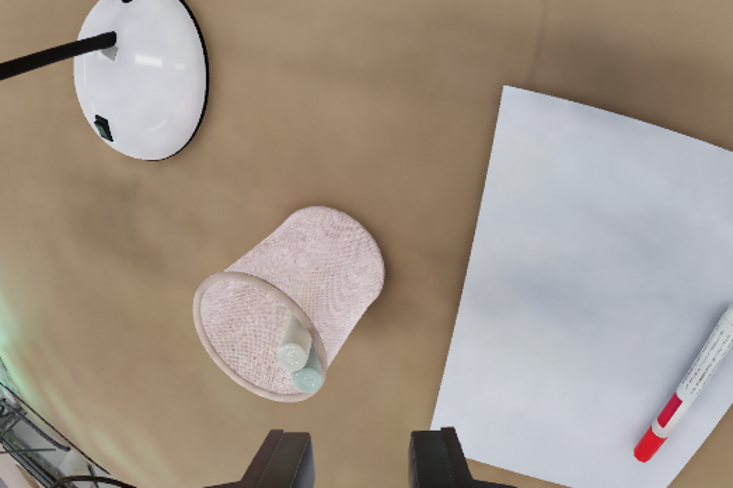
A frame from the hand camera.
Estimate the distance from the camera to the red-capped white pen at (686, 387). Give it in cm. 27.3 cm
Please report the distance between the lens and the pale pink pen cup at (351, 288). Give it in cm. 28.2 cm
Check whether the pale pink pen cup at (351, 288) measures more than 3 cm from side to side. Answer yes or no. yes
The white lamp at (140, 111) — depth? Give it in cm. 28.5 cm
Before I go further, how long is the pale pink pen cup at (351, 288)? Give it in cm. 12.8 cm
